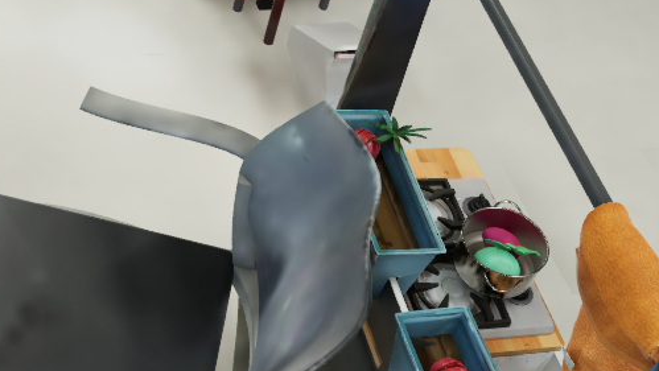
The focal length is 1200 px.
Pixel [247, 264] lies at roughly 186 centimeters from the camera.
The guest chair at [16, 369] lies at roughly 165 centimeters from the camera.
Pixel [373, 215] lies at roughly 152 centimeters from the camera.
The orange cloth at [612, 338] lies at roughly 116 centimeters from the camera.
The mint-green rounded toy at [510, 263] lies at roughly 171 centimeters from the camera.
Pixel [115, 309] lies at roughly 175 centimeters from the camera.
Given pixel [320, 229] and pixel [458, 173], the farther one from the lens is pixel [458, 173].
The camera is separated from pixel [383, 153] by 174 centimeters.
